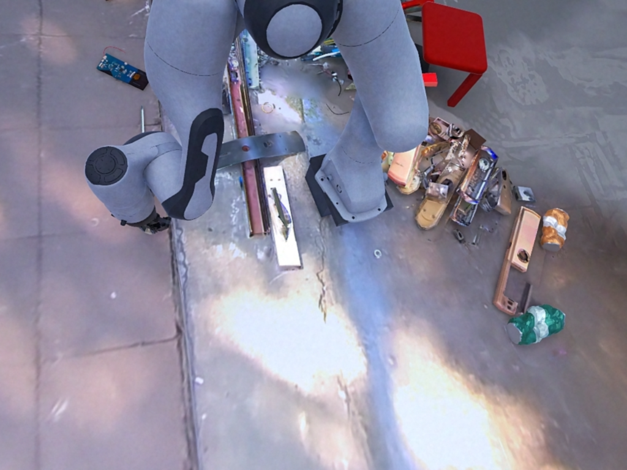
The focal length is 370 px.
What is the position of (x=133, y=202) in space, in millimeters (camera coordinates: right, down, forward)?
(-335, -60, 691)

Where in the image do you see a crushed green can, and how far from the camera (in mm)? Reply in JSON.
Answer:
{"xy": [545, 317], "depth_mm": 1121}

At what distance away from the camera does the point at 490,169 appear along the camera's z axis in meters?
1.225

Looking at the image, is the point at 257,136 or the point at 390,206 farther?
the point at 257,136

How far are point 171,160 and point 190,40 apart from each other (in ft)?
0.850

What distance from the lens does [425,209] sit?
1187mm

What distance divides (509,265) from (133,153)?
3.630 ft

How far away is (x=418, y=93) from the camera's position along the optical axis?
64.1 centimetres

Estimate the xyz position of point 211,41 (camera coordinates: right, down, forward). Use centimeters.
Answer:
(-13.0, -24.6, 47.3)

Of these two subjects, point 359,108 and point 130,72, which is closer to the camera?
point 359,108

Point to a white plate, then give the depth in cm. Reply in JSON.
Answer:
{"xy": [276, 209], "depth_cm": 109.3}

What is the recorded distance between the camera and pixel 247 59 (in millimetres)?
1241

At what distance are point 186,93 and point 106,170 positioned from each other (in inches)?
8.32

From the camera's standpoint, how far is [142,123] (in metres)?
1.042

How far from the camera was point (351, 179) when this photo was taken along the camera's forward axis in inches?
36.18

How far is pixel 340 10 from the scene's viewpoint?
0.460 meters

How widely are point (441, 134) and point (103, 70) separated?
41.42 inches

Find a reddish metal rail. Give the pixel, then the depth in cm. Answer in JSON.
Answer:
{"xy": [242, 120], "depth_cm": 117.3}

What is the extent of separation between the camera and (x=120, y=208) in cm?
70.2

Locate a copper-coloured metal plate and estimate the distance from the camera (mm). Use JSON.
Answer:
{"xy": [523, 233], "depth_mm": 1234}

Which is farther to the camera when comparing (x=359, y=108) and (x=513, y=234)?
(x=513, y=234)

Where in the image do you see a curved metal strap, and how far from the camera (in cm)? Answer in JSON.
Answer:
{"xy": [277, 139], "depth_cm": 116.5}

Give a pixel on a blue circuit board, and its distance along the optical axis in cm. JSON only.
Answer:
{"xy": [123, 71], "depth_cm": 107.5}
